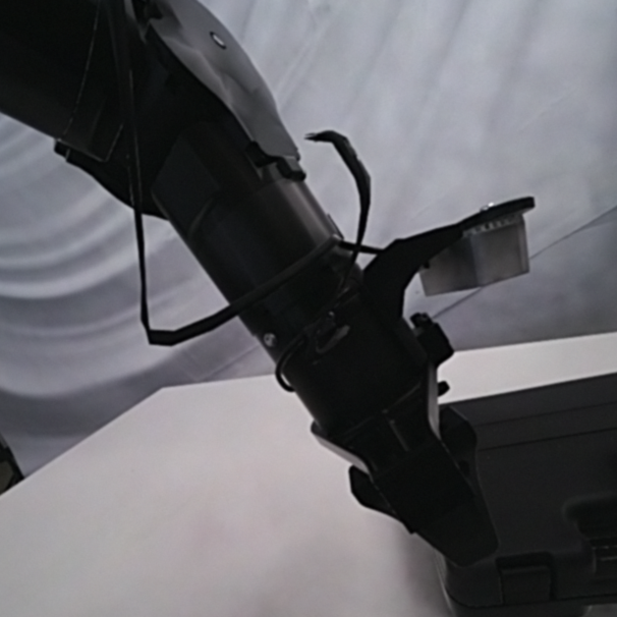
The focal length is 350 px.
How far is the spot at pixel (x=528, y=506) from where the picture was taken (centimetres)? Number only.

21.0

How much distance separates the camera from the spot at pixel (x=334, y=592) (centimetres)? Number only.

23.6

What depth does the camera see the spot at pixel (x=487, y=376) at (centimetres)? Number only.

53.0

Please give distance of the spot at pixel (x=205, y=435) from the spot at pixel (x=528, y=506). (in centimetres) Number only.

49.5

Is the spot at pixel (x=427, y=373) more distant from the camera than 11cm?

yes

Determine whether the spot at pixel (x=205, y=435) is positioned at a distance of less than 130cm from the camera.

yes

